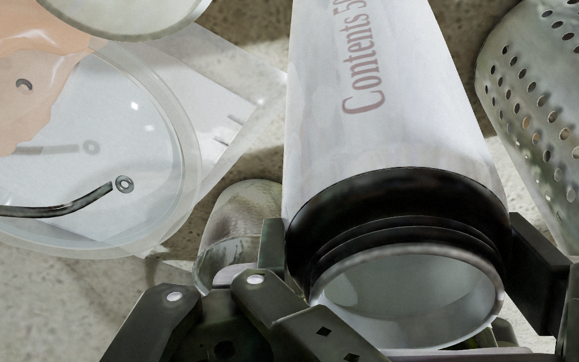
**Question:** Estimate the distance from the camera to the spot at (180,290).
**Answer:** Approx. 0.115 meters.

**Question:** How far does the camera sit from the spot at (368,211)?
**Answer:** Approx. 0.132 meters.

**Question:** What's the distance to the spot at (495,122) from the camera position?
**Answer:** Approx. 0.337 meters.

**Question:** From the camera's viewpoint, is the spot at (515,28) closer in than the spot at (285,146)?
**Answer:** No.

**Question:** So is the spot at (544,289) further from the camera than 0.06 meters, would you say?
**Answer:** Yes.

